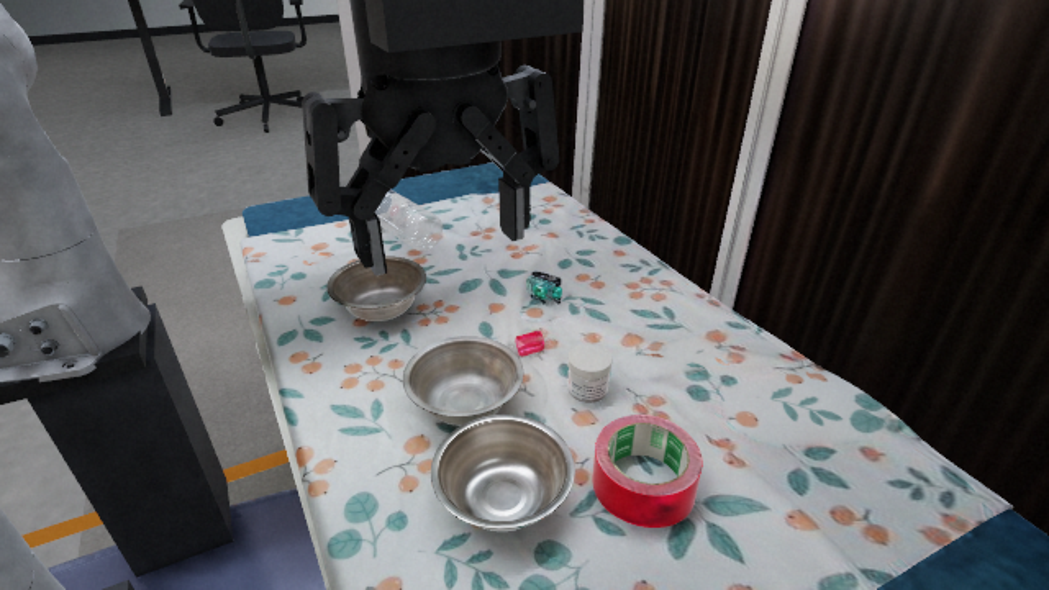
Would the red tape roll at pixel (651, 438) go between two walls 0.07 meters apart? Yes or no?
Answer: no
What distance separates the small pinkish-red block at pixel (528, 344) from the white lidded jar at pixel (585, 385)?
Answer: 0.117 meters
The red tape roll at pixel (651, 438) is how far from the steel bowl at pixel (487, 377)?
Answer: 0.212 meters
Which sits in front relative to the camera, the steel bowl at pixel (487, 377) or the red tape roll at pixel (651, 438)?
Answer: the red tape roll
